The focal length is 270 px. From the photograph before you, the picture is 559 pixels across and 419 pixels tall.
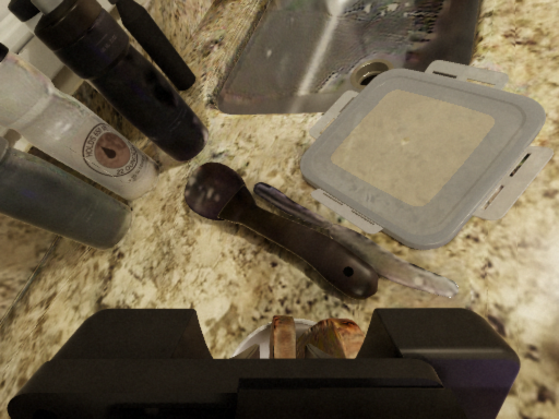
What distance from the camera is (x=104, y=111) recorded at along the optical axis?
1.559ft

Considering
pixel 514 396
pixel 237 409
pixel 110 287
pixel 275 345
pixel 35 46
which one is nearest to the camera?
pixel 237 409

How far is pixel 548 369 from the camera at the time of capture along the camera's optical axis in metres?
0.168

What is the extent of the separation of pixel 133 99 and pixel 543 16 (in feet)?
1.487

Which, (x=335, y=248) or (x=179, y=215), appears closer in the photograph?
(x=335, y=248)

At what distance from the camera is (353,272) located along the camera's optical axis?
0.224 meters

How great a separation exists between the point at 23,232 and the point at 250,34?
532mm

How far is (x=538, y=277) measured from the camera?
190mm

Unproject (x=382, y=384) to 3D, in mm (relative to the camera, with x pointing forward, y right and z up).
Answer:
(37, 14, -24)

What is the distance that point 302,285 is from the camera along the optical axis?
0.827ft

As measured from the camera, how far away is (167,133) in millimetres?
354

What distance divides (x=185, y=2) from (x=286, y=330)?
2.295ft

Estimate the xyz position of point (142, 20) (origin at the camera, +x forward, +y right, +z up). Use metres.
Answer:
(0.408, -0.207, 0.286)

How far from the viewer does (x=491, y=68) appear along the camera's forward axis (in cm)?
28.1

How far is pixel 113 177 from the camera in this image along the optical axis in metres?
0.359

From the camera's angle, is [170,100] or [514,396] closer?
[514,396]

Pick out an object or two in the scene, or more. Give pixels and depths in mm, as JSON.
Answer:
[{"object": "grey water bottle", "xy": [107, 223], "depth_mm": 352}, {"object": "slim black bottle", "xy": [144, 37], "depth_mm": 423}, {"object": "translucent water bottle", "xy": [107, 154], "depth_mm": 340}, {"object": "dark brown spoon", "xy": [343, 272], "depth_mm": 226}, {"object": "knife", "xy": [417, 275], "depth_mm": 218}]

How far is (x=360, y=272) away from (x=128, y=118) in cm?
32.0
